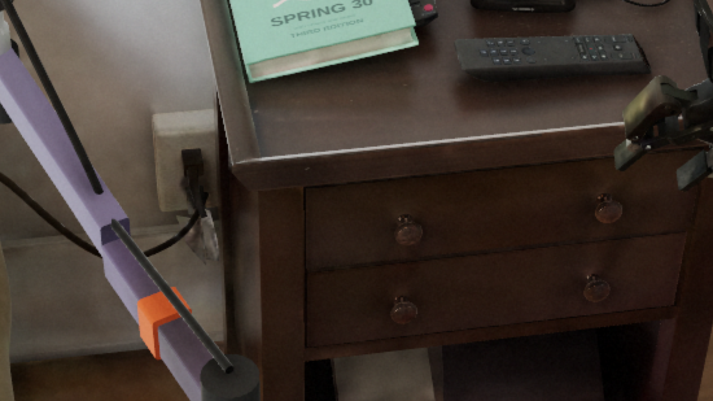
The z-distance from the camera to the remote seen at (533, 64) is 182 centimeters.
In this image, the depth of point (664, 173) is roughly 183 centimeters.
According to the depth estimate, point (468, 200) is 181 centimeters from the camera.
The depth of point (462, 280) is 188 centimeters.
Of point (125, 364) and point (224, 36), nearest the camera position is point (224, 36).
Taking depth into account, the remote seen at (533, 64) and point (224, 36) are 28 centimeters apart.
